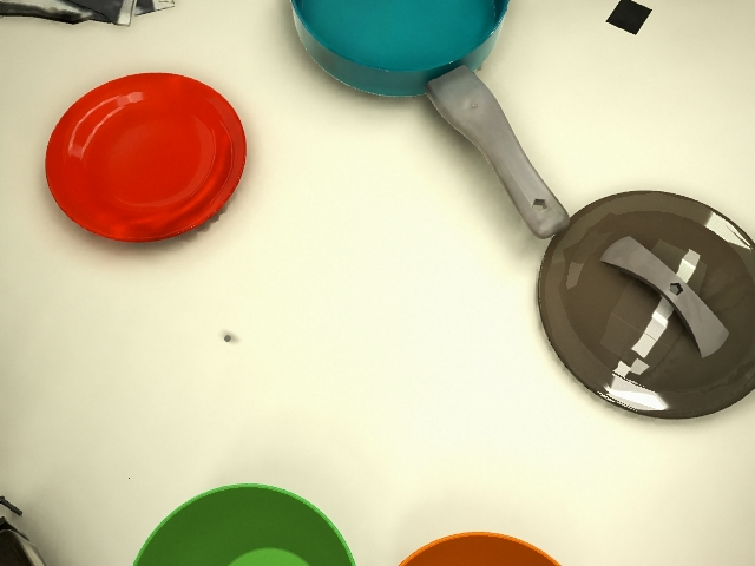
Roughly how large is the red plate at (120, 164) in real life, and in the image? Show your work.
True size ≈ 9.6 cm
Edges: (49, 189), (241, 125)
Size in the image = √((241 - 49)² + (189 - 125)²) = 202 px
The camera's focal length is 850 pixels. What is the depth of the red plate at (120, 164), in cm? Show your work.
Depth = focal length × true size / size in the image = 850 × 9.6 / 202 = 40.4 cm
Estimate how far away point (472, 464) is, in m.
0.370
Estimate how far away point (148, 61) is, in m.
0.444
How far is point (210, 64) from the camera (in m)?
0.444
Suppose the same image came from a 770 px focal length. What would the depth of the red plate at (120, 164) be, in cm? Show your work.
Depth = focal length × true size / size in the image = 770 × 9.6 / 202 = 36.6 cm
